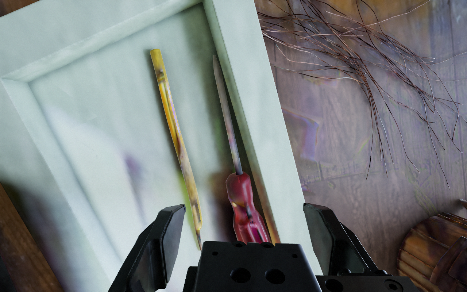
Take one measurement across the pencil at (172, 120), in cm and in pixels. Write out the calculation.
True size ≈ 14.5 cm
Endpoints: (154, 48), (200, 229)
Apparent size = √((200 − 154)² + (229 − 48)²) = 187 px
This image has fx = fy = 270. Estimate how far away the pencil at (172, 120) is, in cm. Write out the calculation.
Distance from the camera = focal length × true size ÷ apparent size = 270 × 14.5 ÷ 187 = 20.9 cm
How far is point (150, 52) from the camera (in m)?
0.198
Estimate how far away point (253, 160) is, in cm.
21.4
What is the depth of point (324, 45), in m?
0.277
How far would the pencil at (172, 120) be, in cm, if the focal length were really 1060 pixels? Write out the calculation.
Distance from the camera = focal length × true size ÷ apparent size = 1060 × 14.5 ÷ 187 = 82.2 cm
